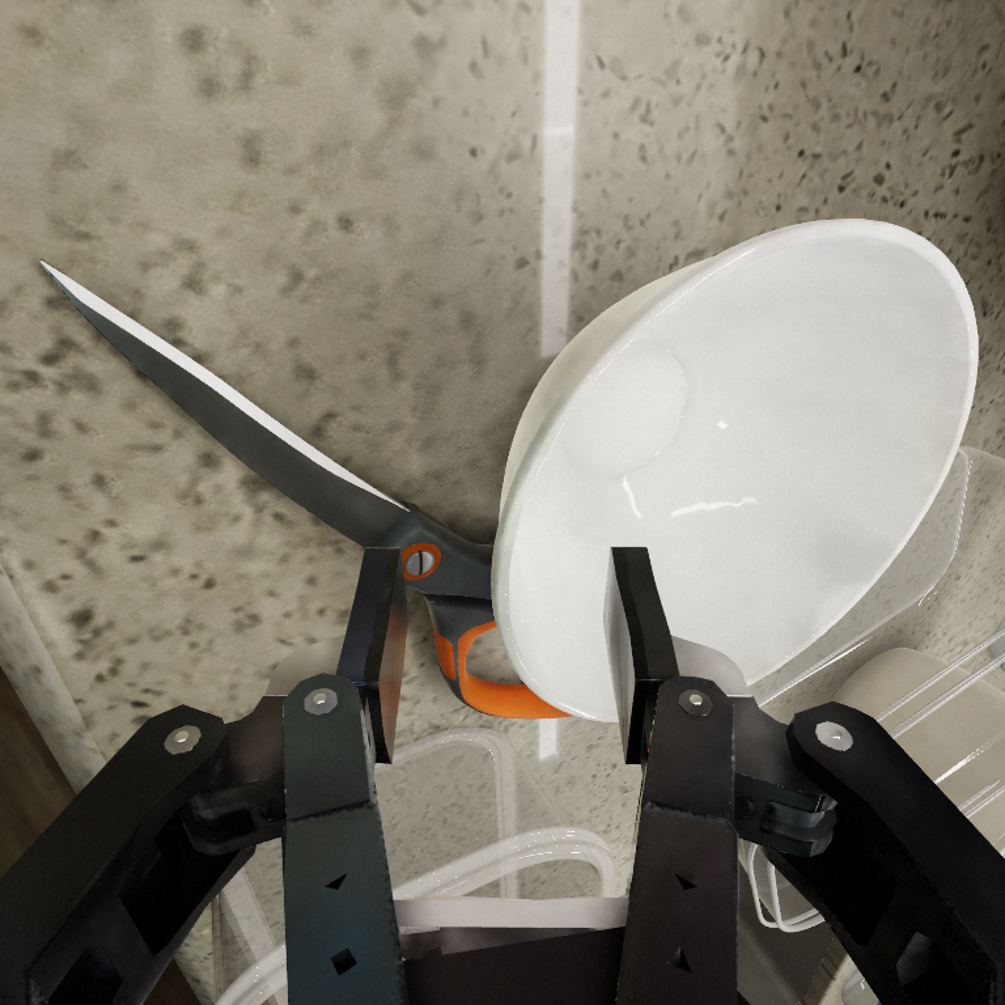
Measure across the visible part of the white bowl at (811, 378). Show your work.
True size ≈ 12.2 cm
Edge pixels: (503, 647), (956, 270)
Size in the image = √((956 − 503)² + (647 − 270)²) = 589 px
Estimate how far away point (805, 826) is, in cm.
10.9
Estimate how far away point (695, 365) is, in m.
0.203
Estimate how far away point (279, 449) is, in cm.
16.7
